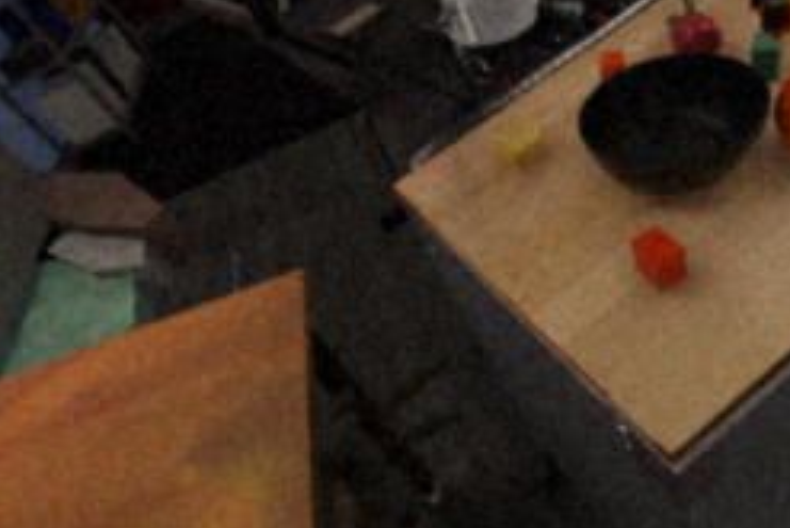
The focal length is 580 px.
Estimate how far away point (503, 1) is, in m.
1.03
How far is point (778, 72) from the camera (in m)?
0.61
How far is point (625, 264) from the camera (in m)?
0.53
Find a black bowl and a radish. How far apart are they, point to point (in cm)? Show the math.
Black bowl: at (682, 132), depth ~ 60.7 cm
Radish: at (711, 36), depth ~ 64.6 cm
Offset across the image ~ 12.3 cm
Depth offset = 64.6 - 60.7 = 3.9 cm
Total distance = sqrt(offset across the image**2 + depth offset**2) = sqrt(12.3**2 + 3.9**2) = 12.9 cm
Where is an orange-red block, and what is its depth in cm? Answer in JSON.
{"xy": [670, 270], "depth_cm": 48.0}
